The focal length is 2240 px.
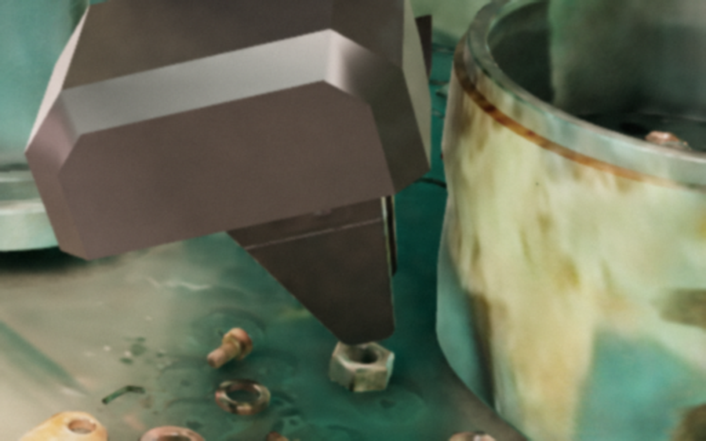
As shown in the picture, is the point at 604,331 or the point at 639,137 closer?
the point at 604,331

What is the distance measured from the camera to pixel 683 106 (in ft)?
1.660

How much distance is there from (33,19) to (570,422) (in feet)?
0.485

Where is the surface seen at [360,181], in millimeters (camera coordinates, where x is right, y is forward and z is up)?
(1, 348, 6)

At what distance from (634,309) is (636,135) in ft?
0.244

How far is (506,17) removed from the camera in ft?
1.552

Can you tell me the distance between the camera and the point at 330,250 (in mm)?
437

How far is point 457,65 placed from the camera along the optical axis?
1.489 ft

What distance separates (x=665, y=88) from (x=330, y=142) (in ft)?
0.579

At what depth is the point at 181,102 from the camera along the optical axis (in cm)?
34.4

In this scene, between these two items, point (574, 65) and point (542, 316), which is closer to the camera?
point (542, 316)

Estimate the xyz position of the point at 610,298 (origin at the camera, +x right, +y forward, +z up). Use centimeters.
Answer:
(4.9, 43.1, -1.5)

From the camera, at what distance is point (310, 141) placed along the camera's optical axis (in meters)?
0.345

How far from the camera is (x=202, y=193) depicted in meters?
0.350

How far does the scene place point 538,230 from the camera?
0.431 meters

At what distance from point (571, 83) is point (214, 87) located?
0.561 ft

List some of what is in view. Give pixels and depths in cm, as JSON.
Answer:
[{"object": "large nut", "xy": [370, 365], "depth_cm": 46.9}, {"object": "small screw", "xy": [222, 354], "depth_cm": 47.1}]
